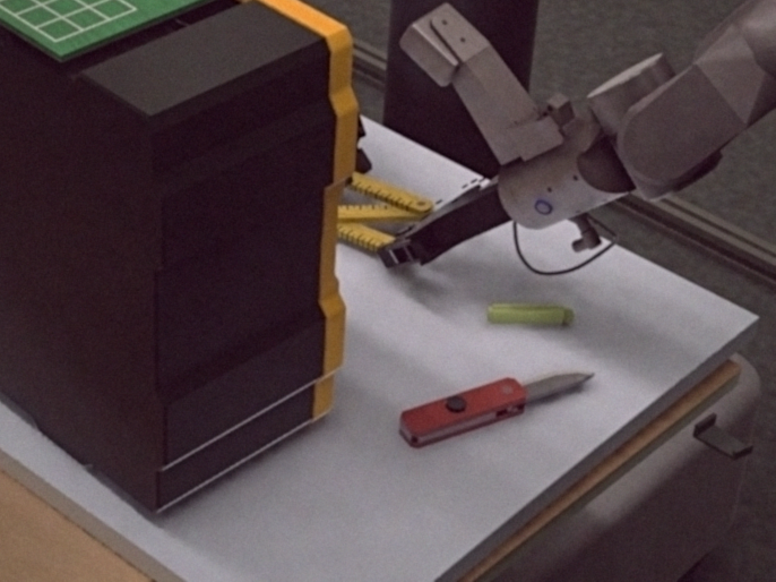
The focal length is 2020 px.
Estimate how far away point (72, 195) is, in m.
1.216
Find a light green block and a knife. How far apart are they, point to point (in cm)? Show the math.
Light green block: pixel (525, 317), depth: about 149.3 cm
Knife: pixel (438, 412), depth: about 138.5 cm
Difference across the image: about 9.3 cm
Depth difference = 149.3 - 138.5 = 10.8 cm
Straight-line distance = sqrt(difference across the image^2 + depth difference^2) = sqrt(9.3^2 + 10.8^2) = 14.3 cm
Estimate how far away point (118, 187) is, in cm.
117.5
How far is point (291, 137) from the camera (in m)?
1.203
